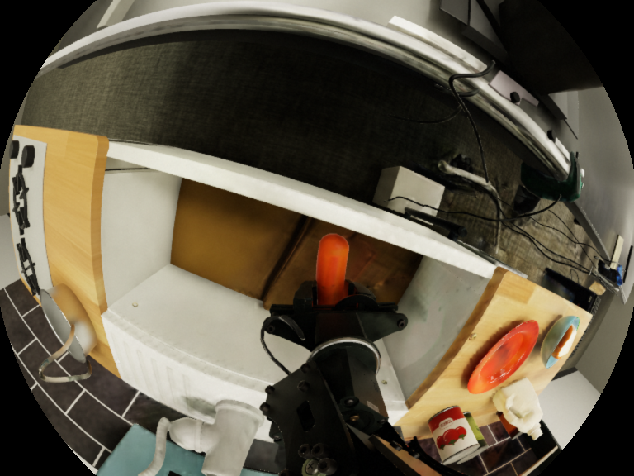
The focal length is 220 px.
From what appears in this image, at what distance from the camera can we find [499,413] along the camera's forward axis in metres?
0.18

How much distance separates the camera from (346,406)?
0.06m

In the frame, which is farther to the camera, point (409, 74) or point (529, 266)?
point (529, 266)

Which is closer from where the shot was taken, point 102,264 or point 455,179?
point 102,264

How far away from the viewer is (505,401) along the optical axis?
148 mm

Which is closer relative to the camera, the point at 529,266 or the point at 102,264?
the point at 102,264

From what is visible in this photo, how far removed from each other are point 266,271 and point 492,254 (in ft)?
2.97

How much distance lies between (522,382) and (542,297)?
0.471ft

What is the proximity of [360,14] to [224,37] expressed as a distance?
11.2cm

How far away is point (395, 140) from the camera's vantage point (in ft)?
2.02

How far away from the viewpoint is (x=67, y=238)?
11.4cm

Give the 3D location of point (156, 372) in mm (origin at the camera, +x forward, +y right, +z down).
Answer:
(149, -155, 130)

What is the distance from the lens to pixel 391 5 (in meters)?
0.10

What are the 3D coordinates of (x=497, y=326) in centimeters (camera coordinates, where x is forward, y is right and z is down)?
(13.7, 15.5, 7.6)

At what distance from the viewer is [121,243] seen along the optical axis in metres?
0.16

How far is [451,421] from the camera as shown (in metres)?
0.15

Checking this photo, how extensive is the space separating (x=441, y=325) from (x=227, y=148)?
0.69m
